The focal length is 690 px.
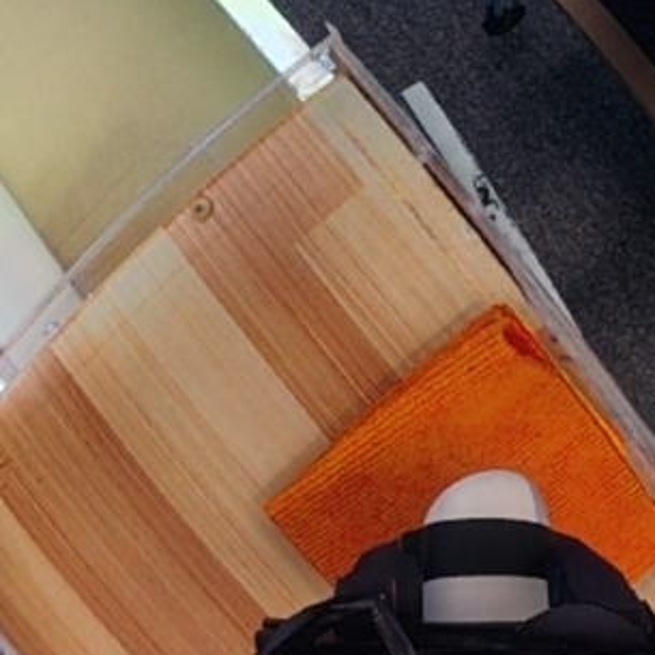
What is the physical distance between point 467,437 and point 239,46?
0.228 m

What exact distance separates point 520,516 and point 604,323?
1.974ft

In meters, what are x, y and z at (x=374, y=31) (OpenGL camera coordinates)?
(0.043, 0.333, -0.727)

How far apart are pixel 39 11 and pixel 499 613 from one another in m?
0.368

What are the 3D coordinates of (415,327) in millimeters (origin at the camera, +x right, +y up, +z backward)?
(27, 0, -212)

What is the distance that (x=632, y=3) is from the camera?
1.532 feet

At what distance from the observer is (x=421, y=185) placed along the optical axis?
209 mm

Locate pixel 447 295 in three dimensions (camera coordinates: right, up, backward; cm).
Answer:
(3.7, 1.0, -20.9)

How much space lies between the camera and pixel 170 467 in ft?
0.749

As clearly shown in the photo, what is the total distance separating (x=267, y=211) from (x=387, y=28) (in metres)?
0.592

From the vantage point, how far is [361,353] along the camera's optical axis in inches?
8.46

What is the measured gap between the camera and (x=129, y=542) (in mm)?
233

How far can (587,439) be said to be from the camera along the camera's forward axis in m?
0.196

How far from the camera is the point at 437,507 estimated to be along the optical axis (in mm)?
158

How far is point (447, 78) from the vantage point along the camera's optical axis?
2.347 ft

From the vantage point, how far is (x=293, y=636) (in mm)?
79
